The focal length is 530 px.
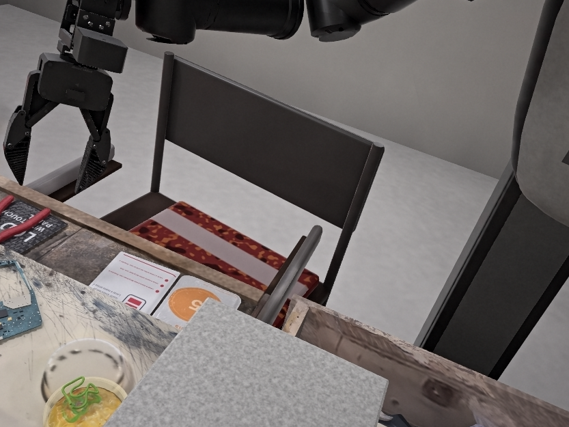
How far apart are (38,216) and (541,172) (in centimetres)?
65.7

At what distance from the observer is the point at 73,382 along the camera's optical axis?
0.43 metres

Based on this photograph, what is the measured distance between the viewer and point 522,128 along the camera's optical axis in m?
0.58

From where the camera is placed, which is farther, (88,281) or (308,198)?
(308,198)

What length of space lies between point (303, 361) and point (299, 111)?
796mm

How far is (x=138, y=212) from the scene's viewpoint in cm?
132.1

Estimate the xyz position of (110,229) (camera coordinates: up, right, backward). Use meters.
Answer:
(-0.023, -0.258, -0.776)

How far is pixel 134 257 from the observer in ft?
2.40

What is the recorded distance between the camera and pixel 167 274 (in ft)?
2.37

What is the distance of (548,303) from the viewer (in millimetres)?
870

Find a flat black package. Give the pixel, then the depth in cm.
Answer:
(48, 227), 75.2 cm

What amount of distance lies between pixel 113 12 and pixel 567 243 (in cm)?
71.2

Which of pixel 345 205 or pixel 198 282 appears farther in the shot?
pixel 345 205

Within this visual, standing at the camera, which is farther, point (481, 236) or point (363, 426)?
point (481, 236)

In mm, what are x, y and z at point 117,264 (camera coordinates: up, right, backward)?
(-70, -227, -714)

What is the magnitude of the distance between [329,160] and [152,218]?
45.0 cm

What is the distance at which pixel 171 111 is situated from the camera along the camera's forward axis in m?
1.29

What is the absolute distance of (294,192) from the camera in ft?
3.96
